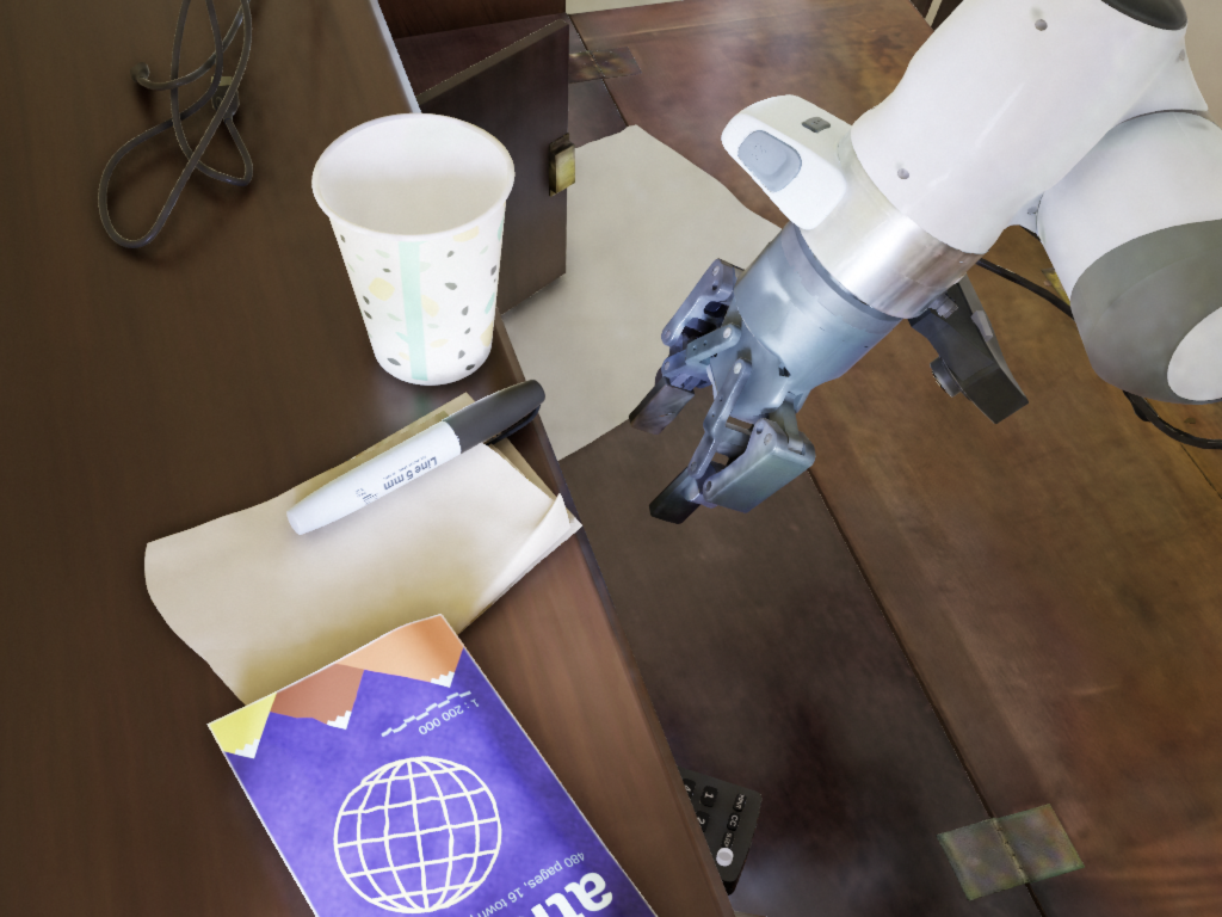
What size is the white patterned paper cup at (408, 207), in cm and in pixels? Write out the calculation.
Physical size ≈ 12.6 cm
Opposite edges: (386, 371), (422, 113)
Apparent size = √((422 − 386)² + (371 − 113)²) = 260 px
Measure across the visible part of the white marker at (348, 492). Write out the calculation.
Physical size ≈ 8.7 cm
Opposite edges: (291, 524), (455, 434)
Apparent size = √((455 − 291)² + (524 − 434)²) = 187 px
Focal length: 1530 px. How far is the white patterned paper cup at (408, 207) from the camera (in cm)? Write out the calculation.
Distance = focal length × physical size / apparent size = 1530 × 12.6 / 260 = 74.1 cm
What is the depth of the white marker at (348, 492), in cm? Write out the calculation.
Distance = focal length × physical size / apparent size = 1530 × 8.7 / 187 = 71.2 cm
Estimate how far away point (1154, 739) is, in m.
0.942
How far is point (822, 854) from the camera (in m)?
0.880
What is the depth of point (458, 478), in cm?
71.7
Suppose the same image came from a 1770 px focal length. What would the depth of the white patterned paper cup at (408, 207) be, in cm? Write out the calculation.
Distance = focal length × physical size / apparent size = 1770 × 12.6 / 260 = 85.8 cm
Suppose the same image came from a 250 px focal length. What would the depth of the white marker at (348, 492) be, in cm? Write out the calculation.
Distance = focal length × physical size / apparent size = 250 × 8.7 / 187 = 11.6 cm
